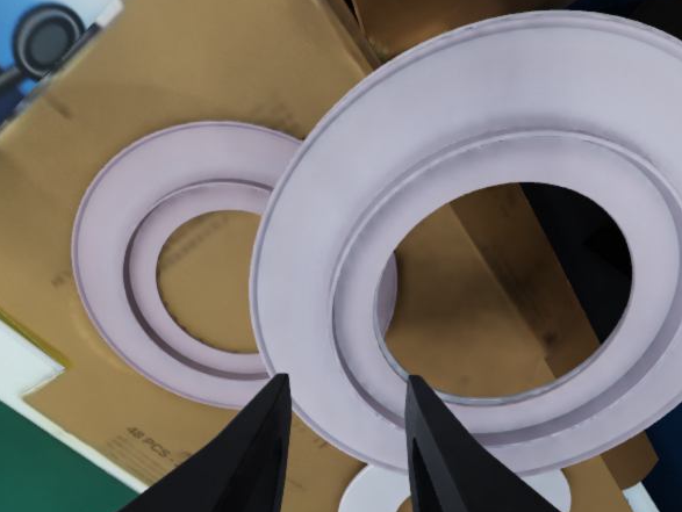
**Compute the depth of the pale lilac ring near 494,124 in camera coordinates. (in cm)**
14

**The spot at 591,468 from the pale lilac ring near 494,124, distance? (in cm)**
33

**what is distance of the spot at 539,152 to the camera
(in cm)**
14

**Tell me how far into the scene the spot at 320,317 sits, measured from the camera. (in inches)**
7

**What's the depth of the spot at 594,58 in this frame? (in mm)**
129

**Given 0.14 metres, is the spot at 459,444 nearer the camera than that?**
yes

